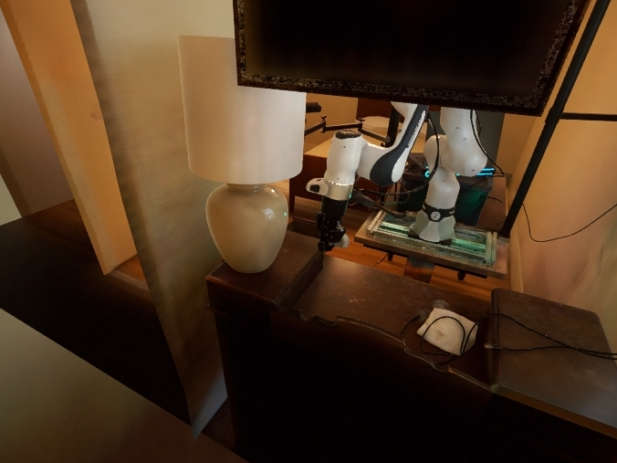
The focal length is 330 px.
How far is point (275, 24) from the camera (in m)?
0.507
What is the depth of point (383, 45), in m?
0.453
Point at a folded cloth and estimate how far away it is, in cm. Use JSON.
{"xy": [446, 335], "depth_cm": 92.0}
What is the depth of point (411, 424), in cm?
86.7
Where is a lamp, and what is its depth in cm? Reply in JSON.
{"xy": [267, 147], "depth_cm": 71.4}
